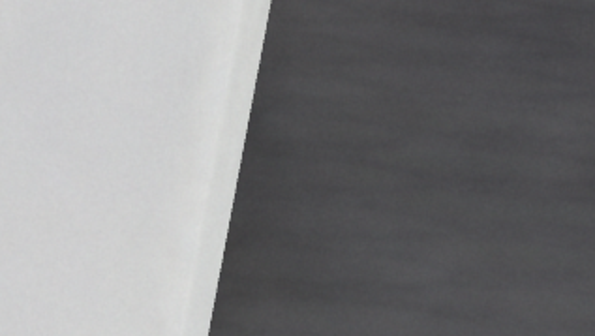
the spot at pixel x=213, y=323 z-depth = 32.3cm
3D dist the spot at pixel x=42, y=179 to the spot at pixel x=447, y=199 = 15.6cm
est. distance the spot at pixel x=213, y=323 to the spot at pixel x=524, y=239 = 4.5cm
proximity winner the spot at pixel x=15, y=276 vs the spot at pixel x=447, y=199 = the spot at pixel x=15, y=276
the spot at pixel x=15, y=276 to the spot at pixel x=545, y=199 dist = 15.9cm
